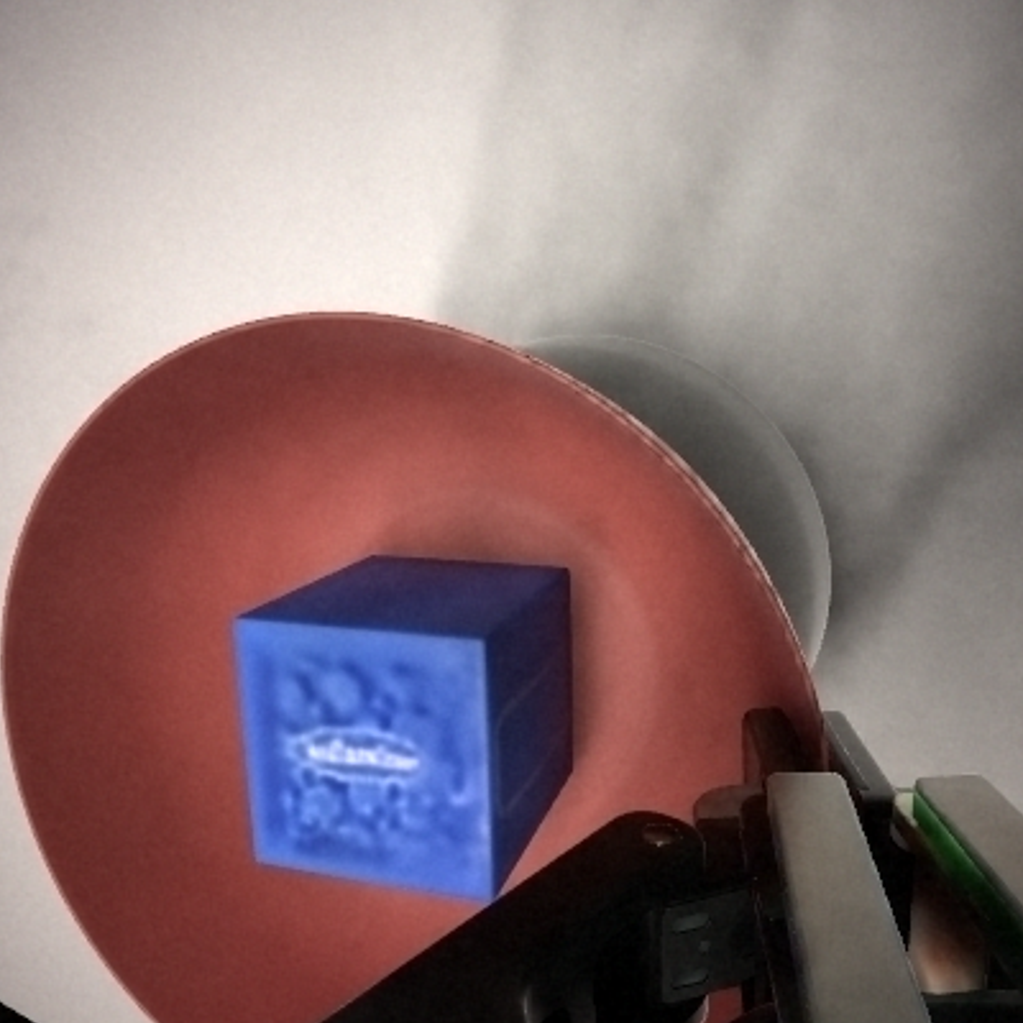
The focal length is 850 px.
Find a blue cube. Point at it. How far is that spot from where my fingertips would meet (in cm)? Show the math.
Where the fingertips would meet: pixel (794, 754), depth ~ 16.4 cm
Blue cube: pixel (369, 753), depth ~ 16.8 cm
Forward = object depth - fingertip depth = 16.8 - 16.4 = 0.4 cm
Right of the fingertips ~ -8.3 cm
Down from the fingertips ~ 0.1 cm
Total distance = sqrt(forward**2 + right**2 + down**2) = sqrt(0.4**2 + (-8.3)**2 + 0.1**2) = 8.3 cm
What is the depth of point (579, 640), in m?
0.210
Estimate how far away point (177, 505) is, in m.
0.199
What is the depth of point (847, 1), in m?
0.254
